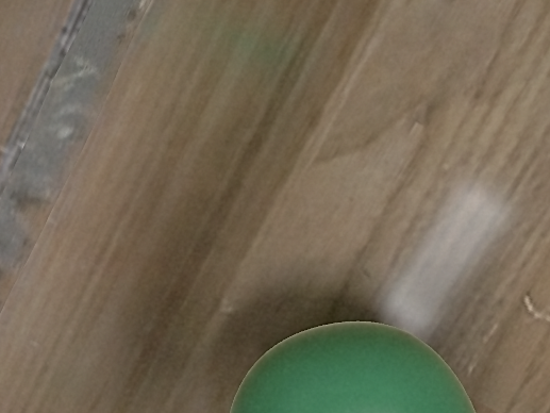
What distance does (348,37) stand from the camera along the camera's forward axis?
170 millimetres

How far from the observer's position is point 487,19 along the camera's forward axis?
16.6 centimetres

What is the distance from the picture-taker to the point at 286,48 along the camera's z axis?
0.17 m

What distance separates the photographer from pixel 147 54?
17.7cm

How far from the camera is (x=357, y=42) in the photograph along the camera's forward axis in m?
0.17

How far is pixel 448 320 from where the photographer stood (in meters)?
0.17

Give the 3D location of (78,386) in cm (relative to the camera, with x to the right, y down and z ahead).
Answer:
(-6.9, 6.4, 18.1)

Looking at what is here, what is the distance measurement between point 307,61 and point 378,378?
0.10 metres

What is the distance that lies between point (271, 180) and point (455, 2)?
0.261 feet

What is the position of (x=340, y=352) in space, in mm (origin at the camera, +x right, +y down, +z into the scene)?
(16, 35, 117)

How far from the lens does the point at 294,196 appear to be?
173 millimetres

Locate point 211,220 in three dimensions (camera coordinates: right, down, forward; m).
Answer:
(-0.021, 0.006, 0.176)

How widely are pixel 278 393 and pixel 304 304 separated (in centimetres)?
6.0

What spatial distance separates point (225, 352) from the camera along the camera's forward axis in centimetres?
17.6

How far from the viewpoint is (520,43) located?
0.17 meters

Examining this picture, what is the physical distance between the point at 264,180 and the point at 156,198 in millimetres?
36
